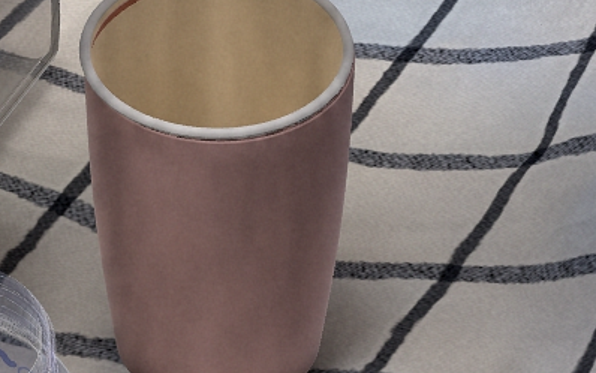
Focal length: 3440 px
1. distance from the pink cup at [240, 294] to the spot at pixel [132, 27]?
80 mm
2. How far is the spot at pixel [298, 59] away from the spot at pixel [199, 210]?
65 mm
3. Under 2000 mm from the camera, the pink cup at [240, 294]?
Yes
